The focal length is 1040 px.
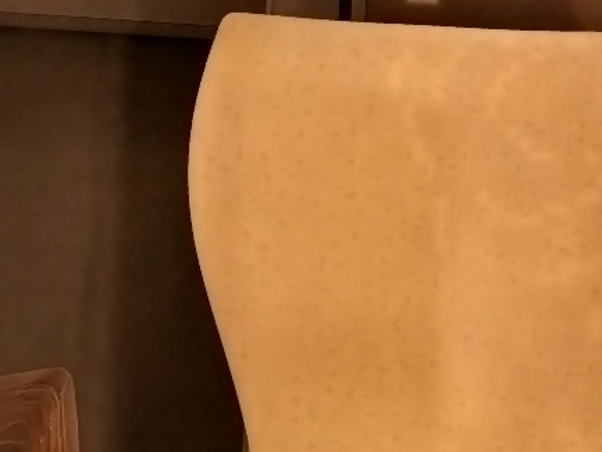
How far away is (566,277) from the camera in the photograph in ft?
0.547

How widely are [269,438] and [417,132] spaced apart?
53 millimetres

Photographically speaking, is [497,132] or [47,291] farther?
[47,291]

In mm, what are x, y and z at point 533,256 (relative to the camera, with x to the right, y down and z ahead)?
(37, 5, 166)

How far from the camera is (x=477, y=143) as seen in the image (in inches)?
6.41

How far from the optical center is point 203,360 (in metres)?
0.682

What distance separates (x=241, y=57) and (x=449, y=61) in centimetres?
3.2

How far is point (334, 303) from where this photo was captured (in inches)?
6.51

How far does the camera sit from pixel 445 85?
0.161 metres

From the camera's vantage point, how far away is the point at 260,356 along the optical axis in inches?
6.55

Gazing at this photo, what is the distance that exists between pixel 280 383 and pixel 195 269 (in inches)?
20.22

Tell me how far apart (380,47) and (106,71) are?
523mm

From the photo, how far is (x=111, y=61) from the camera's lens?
2.169ft

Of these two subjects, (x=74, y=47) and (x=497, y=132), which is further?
(x=74, y=47)

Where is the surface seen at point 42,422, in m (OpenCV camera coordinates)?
(-0.027, 0.021, 0.117)

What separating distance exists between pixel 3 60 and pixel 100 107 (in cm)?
6.4

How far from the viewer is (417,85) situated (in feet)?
0.529

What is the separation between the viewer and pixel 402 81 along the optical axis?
0.161 metres

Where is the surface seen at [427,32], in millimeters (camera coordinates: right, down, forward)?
(20, -30, 161)
